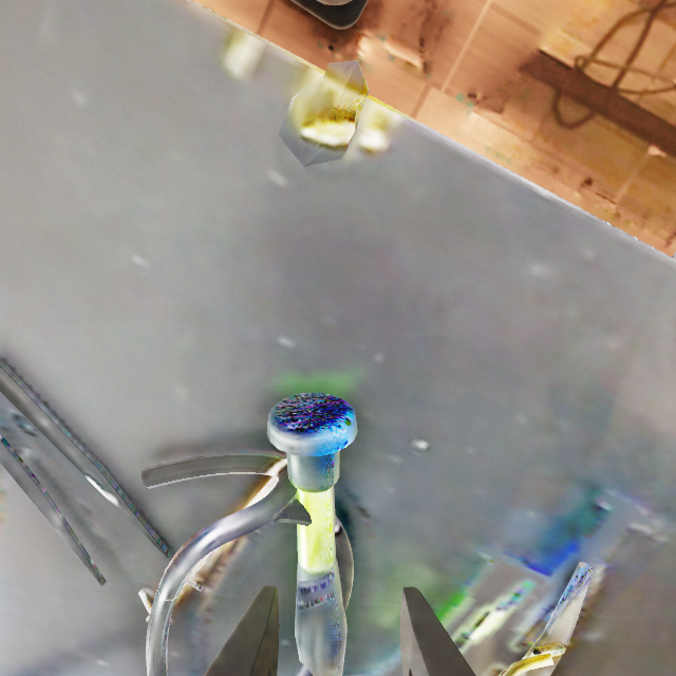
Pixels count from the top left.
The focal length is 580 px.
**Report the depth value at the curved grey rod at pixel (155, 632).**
128 millimetres

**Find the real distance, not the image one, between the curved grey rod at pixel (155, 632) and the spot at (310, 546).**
40 millimetres

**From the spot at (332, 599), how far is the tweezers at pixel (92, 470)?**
61 millimetres

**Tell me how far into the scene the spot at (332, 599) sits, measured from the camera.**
130 millimetres

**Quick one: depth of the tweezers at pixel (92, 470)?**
129 millimetres

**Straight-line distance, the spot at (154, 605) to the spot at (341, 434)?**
58 millimetres

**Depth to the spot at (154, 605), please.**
125 millimetres

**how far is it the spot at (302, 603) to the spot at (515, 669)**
58 millimetres

